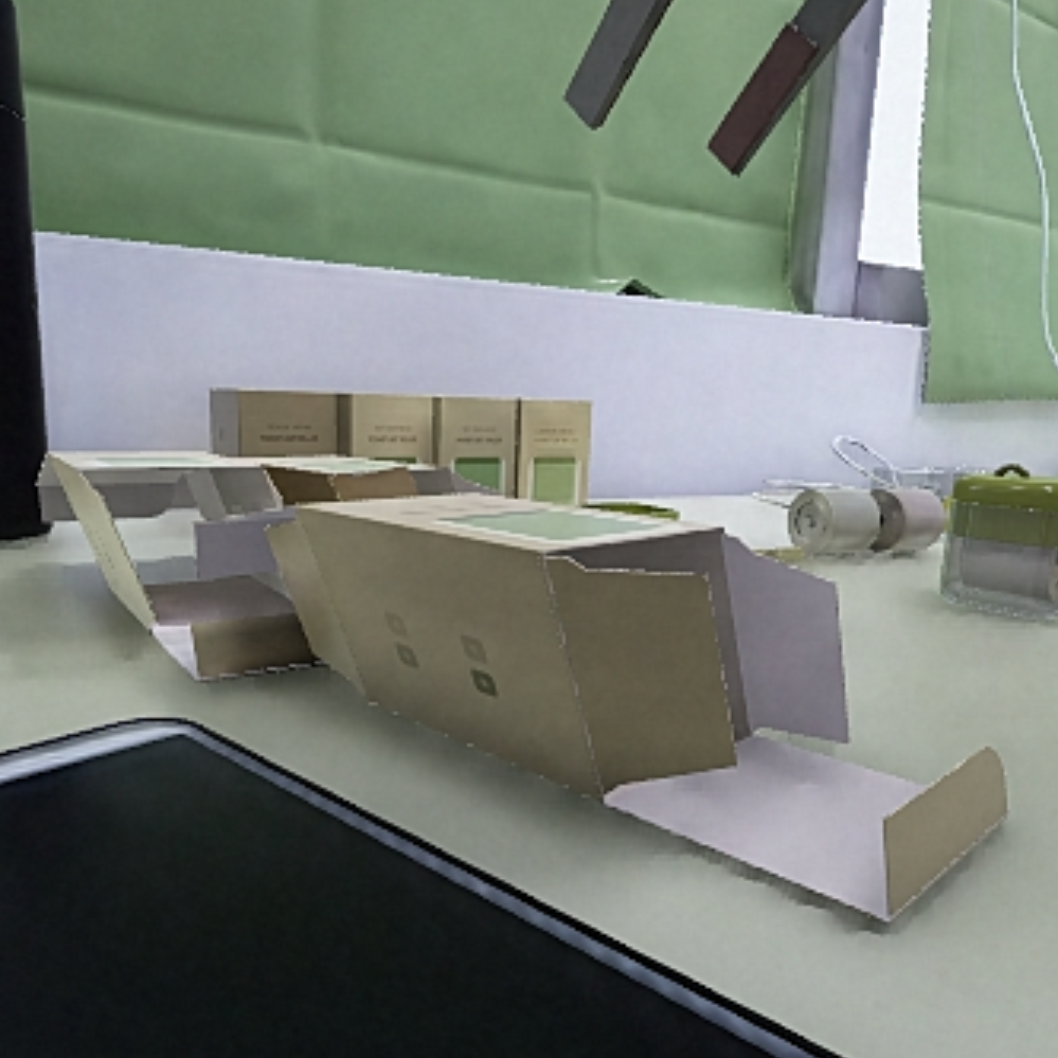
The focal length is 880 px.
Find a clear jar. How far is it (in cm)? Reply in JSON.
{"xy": [1018, 576], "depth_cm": 30.0}
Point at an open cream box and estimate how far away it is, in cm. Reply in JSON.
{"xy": [255, 608], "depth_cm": 27.7}
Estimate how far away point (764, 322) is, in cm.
67.4
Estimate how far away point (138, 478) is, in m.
0.334
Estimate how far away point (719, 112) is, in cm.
77.2
